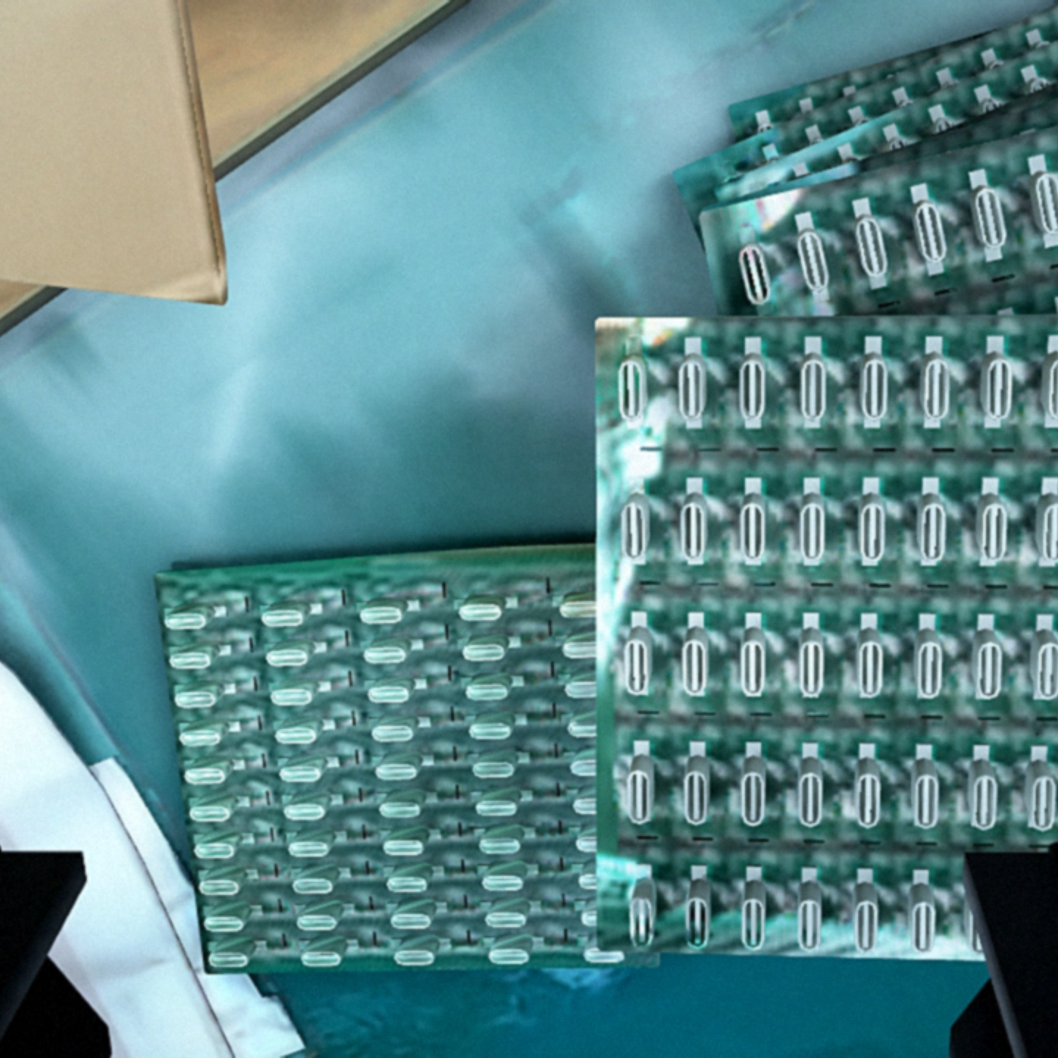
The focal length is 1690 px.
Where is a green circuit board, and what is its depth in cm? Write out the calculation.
Pixel: (510, 860)
Edge pixels: (389, 552), (423, 969)
Size in pixels = sqrt((423 - 389)**2 + (969 - 552)**2) = 418 px
True size ~ 8.0 cm
Distance from the camera = focal length * true size / size in pixels = 1690 * 8.0 / 418 = 32.3 cm
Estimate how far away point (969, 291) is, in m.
0.220
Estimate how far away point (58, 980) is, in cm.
15.1
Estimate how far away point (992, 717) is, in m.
0.225
